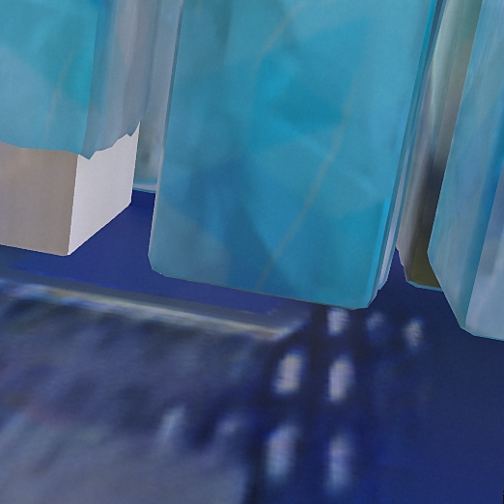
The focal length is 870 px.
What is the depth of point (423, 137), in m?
0.353
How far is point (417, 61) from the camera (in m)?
0.229
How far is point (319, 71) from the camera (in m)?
0.232
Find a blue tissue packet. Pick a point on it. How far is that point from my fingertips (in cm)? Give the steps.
Where the fingertips would meet: pixel (153, 445), depth ~ 9.9 cm
Blue tissue packet: pixel (305, 143), depth ~ 23.7 cm
Forward = object depth - fingertip depth = 23.7 - 9.9 = 13.8 cm
Right of the fingertips ~ 3.4 cm
Down from the fingertips ~ -5.6 cm
Straight-line distance = sqrt(forward**2 + right**2 + down**2) = sqrt(13.8**2 + 3.4**2 + (-5.6)**2) = 15.3 cm
